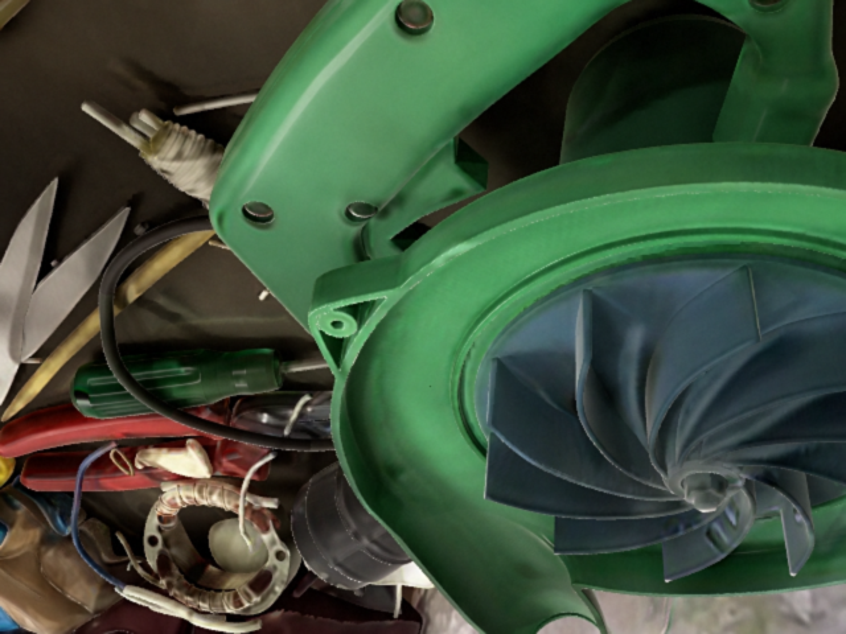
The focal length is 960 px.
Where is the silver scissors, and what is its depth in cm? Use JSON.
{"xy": [23, 337], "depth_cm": 42.5}
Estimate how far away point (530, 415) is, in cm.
24.0
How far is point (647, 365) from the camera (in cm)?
22.7
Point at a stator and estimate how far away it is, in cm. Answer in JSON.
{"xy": [262, 556], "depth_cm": 50.7}
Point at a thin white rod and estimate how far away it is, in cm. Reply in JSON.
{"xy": [192, 107], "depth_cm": 33.1}
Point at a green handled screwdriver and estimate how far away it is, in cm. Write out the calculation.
Pixel: (205, 387)
Opposite edges: (223, 351), (227, 397)
Size in pixels = √((227 − 223)² + (397 − 351)²) = 46 px
Real size ≈ 2.1 cm
Distance = focal length × real size / size in pixels = 960 × 2.1 / 46 = 43.8 cm
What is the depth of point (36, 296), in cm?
40.2
